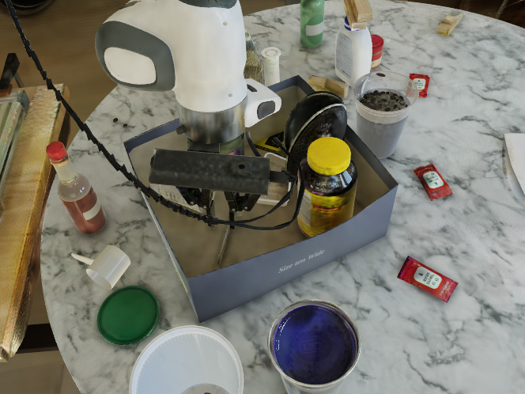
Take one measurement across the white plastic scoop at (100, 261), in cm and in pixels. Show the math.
Actual size: about 6.0 cm
Opposite edges: (87, 275), (116, 246)
Size in pixels = sqrt((116 - 87)^2 + (275 - 246)^2) = 41 px
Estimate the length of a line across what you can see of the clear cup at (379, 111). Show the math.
Actual size: about 8.5 cm
Opposite edges: (355, 100), (404, 123)
Size in pixels = sqrt((404 - 355)^2 + (123 - 100)^2) = 54 px
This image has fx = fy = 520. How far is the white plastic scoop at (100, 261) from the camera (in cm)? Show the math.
Depth = focal length * actual size / size in pixels = 520 * 6.0 / 41 = 76.1 cm
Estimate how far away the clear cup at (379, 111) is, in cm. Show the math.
Depth = focal length * actual size / size in pixels = 520 * 8.5 / 54 = 81.9 cm
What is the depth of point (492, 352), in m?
0.639
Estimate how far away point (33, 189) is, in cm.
94.6
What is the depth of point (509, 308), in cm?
67.3
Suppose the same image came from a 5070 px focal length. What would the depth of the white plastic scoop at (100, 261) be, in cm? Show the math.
Depth = focal length * actual size / size in pixels = 5070 * 6.0 / 41 = 742.0 cm
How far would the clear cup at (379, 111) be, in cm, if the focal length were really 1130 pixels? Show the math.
Depth = focal length * actual size / size in pixels = 1130 * 8.5 / 54 = 177.9 cm
